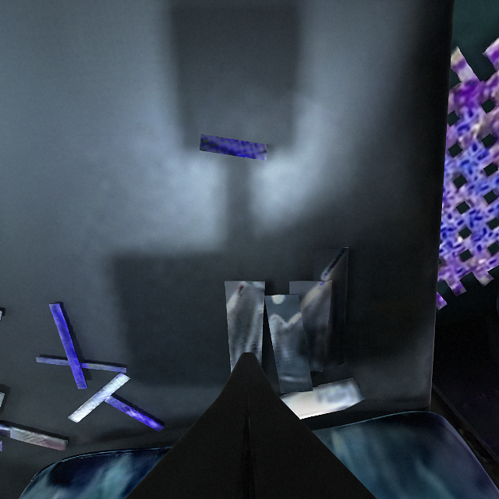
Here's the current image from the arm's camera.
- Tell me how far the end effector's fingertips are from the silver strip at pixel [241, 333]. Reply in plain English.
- The gap is 1.9 centimeters.
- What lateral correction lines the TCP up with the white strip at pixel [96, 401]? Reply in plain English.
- Should be 7.2 centimeters to the left.
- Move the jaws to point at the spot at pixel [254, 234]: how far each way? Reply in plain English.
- Translate 0.3 centimeters to the right and 4.4 centimeters up.
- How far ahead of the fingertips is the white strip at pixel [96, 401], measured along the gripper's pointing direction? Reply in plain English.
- Roughly 1.9 centimeters ahead of the tips.
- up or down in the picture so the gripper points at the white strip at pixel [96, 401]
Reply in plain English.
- The answer is down.
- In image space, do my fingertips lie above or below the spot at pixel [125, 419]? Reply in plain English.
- In the camera image, the fingertips are above the spot at pixel [125, 419].
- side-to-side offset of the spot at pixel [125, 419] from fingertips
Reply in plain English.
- From here, 6.1 centimeters to the left.
